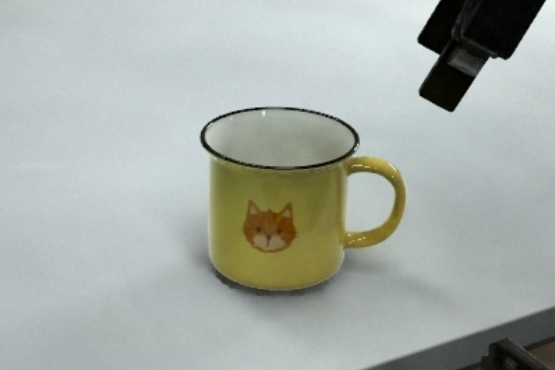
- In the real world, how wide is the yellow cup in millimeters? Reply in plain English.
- Somewhere near 120 millimeters.
